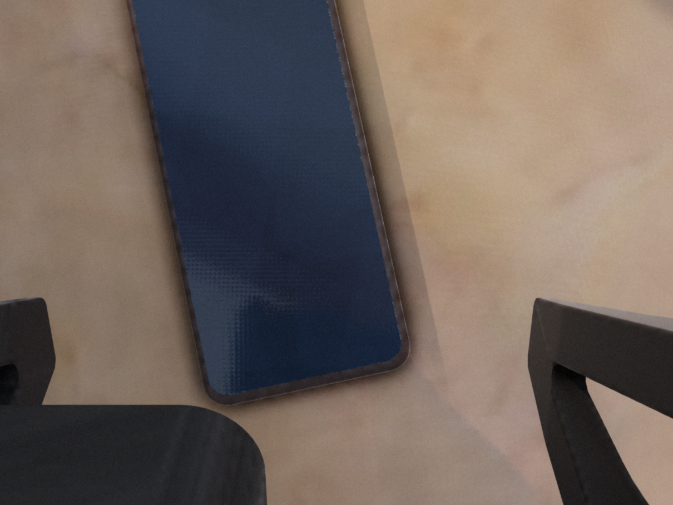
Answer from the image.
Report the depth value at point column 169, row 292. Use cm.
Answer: 27.7 cm
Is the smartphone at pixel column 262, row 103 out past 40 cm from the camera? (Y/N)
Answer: N
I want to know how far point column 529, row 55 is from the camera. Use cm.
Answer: 27.9 cm
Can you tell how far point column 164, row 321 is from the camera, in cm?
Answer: 27.7 cm
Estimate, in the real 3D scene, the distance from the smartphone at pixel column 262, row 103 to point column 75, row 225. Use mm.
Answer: 87 mm
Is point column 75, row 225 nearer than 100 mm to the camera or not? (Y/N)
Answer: N
